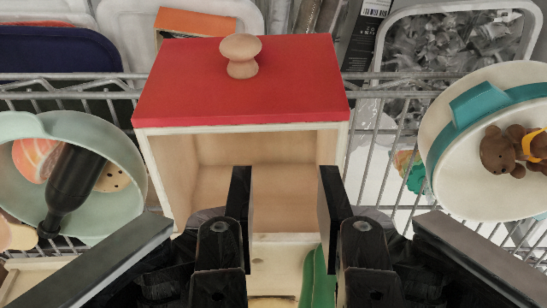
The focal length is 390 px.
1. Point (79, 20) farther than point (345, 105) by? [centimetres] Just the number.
47.3
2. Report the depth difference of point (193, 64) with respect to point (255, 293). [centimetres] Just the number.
-6.6
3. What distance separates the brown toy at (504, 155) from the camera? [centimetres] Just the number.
32.1
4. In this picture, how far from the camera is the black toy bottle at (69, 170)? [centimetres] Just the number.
29.3
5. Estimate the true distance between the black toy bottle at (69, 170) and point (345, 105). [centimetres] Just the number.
21.2
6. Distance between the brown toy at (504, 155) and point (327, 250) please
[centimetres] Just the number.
26.3
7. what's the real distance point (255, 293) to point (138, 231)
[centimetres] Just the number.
22.4
